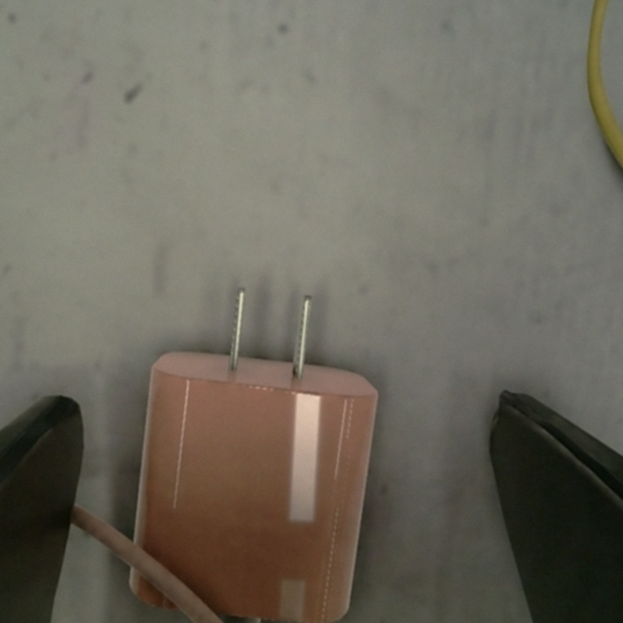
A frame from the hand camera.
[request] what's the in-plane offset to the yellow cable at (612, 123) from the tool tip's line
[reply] right 0.069 m, up 0.065 m
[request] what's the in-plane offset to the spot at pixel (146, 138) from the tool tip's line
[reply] left 0.029 m, up 0.062 m
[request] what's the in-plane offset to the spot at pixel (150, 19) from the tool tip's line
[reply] left 0.028 m, up 0.086 m
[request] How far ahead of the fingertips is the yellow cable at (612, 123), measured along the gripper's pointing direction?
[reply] 0.024 m
